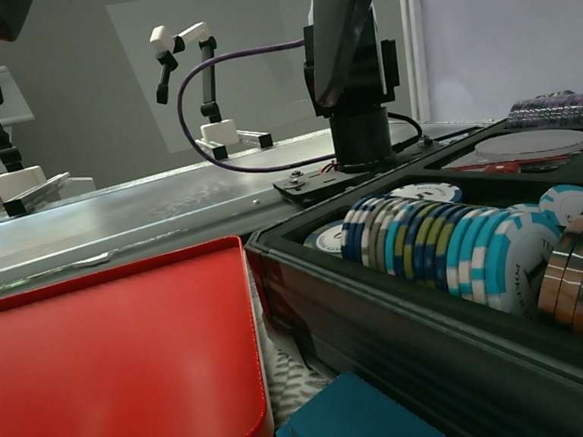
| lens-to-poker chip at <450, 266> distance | 9.7cm |
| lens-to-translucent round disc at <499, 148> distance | 21.8cm |
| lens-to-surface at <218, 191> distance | 51.6cm |
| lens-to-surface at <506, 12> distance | 52.7cm |
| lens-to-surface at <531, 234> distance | 9.7cm |
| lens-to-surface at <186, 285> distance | 25.5cm |
